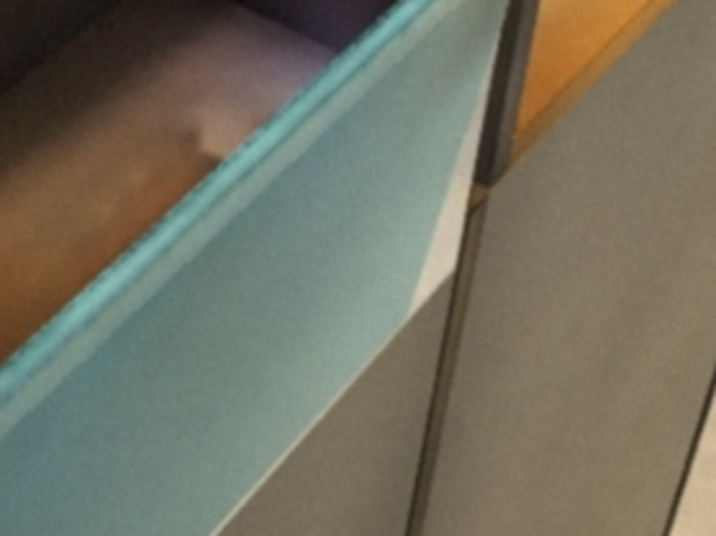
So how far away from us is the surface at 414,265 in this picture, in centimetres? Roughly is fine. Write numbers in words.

Forty-five centimetres.

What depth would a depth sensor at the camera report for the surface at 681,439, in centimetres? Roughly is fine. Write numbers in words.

One hundred four centimetres.

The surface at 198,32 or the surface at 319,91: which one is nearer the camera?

The surface at 319,91.

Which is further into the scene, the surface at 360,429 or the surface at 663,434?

The surface at 663,434.

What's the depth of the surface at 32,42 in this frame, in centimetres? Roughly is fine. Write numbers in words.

Forty-two centimetres.

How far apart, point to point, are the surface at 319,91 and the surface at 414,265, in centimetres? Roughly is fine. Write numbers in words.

Twelve centimetres.

